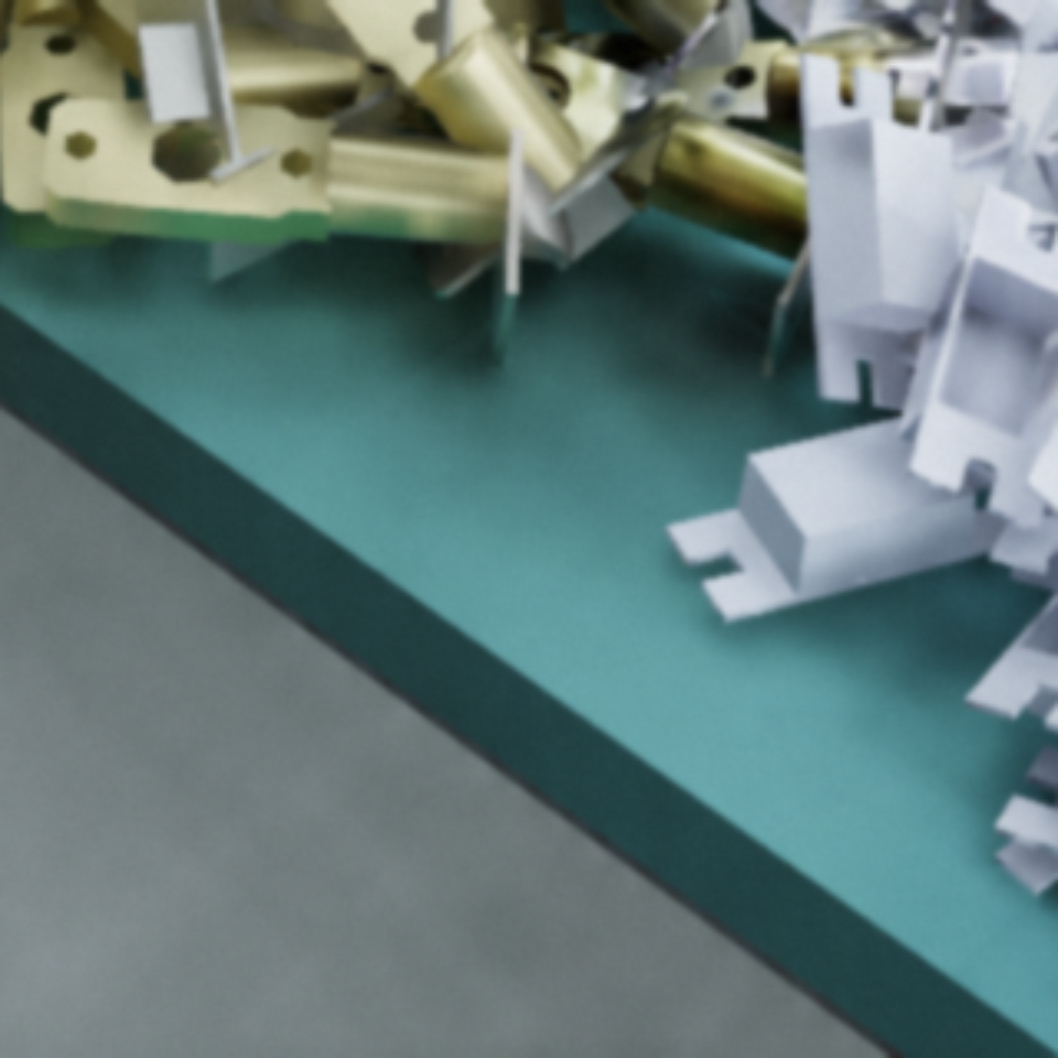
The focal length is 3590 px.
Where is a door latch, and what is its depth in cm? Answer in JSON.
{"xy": [81, 186], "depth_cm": 65.8}
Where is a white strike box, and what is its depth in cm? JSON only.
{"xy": [1033, 345], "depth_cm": 63.7}
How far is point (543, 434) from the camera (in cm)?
65.6
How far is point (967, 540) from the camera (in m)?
0.628
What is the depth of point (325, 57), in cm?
67.9
